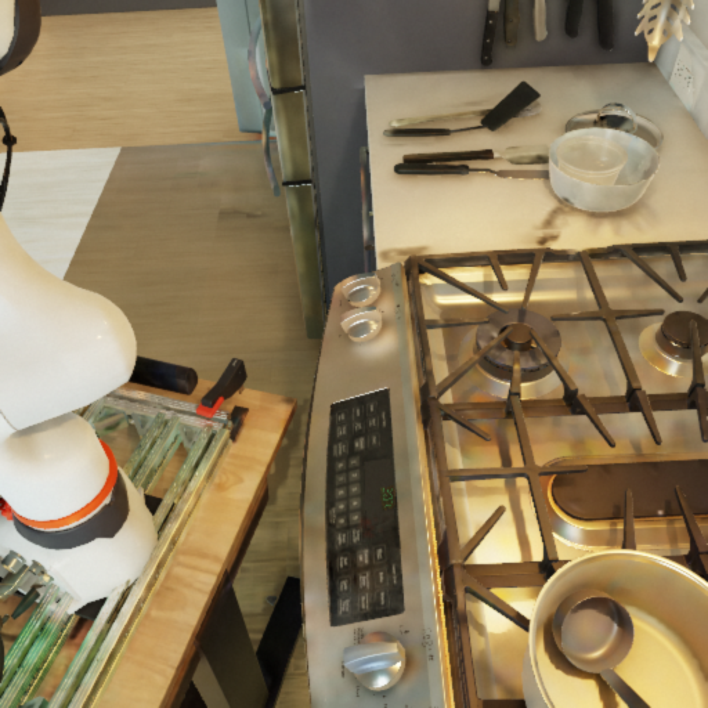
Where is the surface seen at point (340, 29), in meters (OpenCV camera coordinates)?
(-0.028, -0.682, 1.454)

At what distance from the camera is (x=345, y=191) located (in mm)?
1745

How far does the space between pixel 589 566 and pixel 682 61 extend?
1174 millimetres

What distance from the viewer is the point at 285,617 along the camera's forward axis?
4.912 feet

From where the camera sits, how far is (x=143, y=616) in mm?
852

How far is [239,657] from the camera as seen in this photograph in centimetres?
113.8

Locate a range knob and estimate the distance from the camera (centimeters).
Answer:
(365, 289), 99.0 centimeters

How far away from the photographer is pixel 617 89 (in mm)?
1430

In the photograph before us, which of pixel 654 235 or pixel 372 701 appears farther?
pixel 654 235

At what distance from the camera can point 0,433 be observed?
2.069ft

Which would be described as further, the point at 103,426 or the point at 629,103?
the point at 629,103

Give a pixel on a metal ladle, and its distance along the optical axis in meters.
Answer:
[575, 620], 0.618 meters

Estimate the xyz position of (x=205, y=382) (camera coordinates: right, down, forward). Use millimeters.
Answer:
(-242, 46, 1126)

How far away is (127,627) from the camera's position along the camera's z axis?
0.819m

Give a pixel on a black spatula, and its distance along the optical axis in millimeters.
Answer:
(527, 93), 1331 millimeters

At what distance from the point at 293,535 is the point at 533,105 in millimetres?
1150

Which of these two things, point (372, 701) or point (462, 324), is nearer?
point (372, 701)

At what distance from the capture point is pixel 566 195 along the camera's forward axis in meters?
1.136

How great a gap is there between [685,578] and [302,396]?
156.9cm

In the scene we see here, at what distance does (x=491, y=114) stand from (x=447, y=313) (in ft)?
1.741
